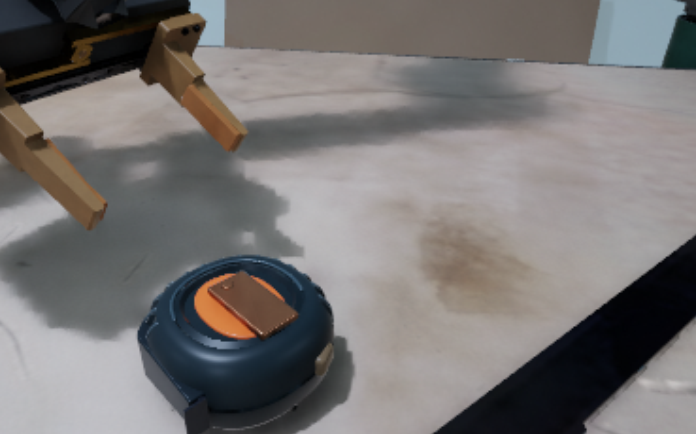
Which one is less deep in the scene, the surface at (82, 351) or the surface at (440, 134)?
surface at (82, 351)
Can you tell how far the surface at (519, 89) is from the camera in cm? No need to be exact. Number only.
55
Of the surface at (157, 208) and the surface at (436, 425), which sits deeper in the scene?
surface at (157, 208)
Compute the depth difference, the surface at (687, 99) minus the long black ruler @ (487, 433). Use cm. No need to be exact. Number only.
34
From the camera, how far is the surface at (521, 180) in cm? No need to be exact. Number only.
38
